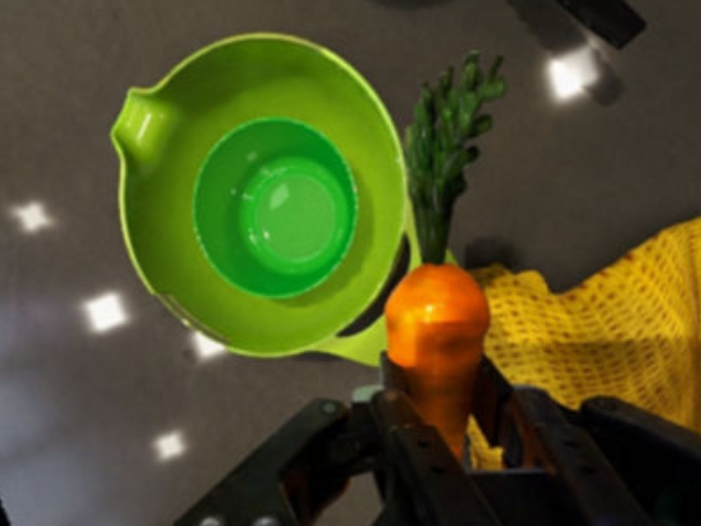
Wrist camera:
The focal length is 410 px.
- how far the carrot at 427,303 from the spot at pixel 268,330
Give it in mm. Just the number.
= 181
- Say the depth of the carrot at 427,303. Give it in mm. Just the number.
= 135
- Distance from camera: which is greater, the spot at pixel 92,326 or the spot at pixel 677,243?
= spot at pixel 92,326
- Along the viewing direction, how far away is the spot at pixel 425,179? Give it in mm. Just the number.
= 146
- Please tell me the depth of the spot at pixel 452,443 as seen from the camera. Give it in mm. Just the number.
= 140
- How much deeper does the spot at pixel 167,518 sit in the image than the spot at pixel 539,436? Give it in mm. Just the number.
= 277
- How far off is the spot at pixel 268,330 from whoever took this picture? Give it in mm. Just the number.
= 290
